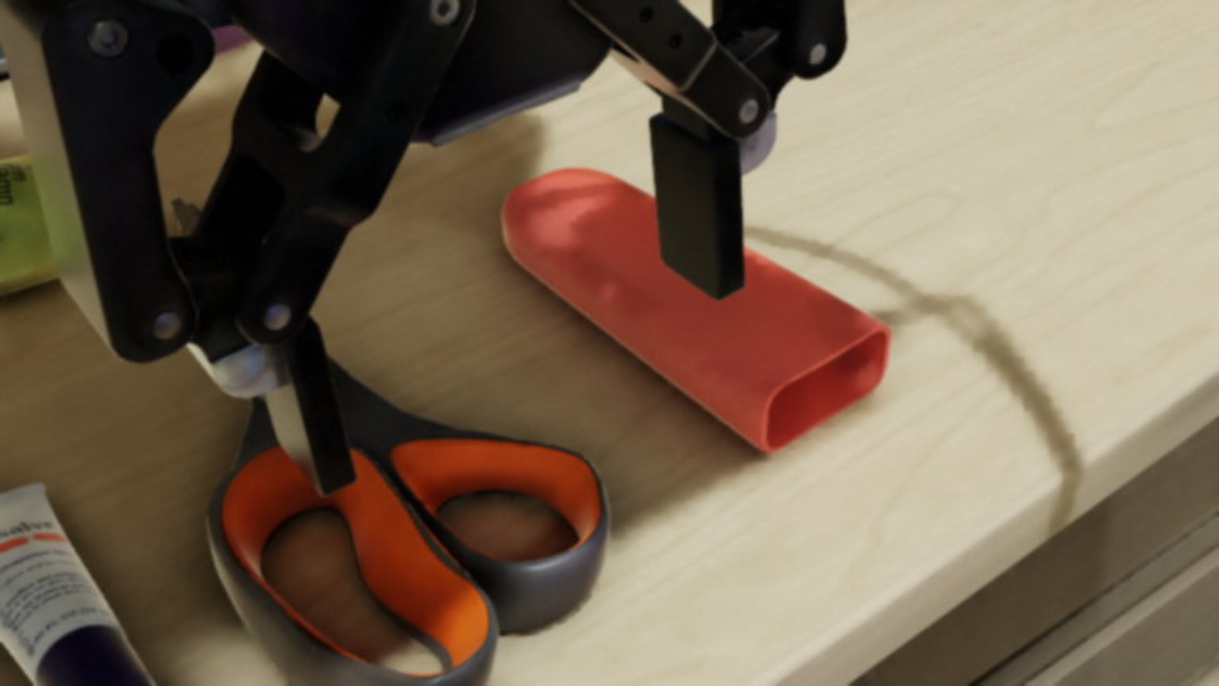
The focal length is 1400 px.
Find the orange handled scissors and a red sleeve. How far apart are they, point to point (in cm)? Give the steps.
Orange handled scissors: pixel (272, 493), depth ≈ 30.4 cm
Red sleeve: pixel (773, 326), depth ≈ 32.4 cm
Gap in the image plane ≈ 11.7 cm
Depth gap = 32.4 - 30.4 = 2.0 cm
Total distance = sqrt(gap in the image plane^2 + depth gap^2) = sqrt(11.7^2 + 2.0^2) = 11.9 cm
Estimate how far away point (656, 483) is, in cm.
31.4
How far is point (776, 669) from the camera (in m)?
0.273
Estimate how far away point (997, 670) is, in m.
0.571
